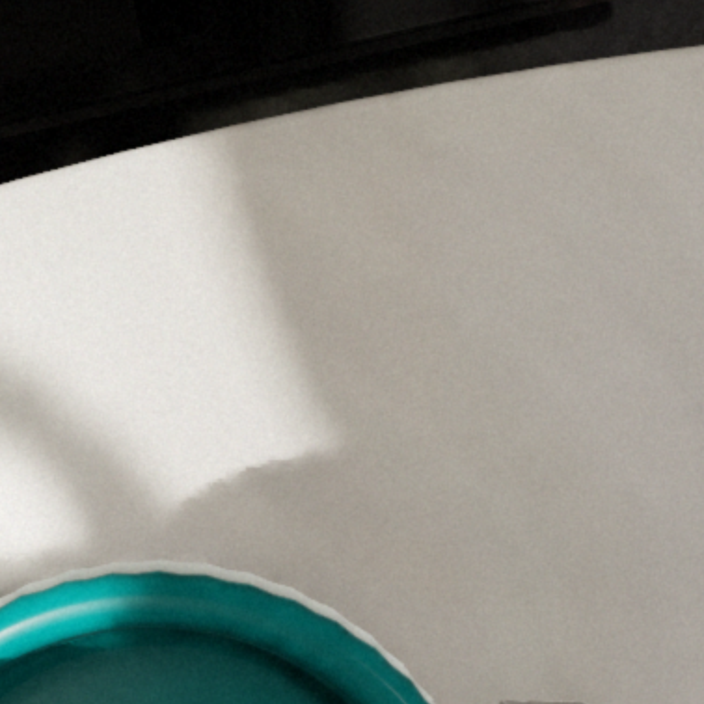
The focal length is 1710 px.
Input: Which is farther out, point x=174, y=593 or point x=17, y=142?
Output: point x=17, y=142
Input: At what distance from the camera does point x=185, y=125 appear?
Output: 91.1 cm
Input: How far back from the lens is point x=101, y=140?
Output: 90.7 cm
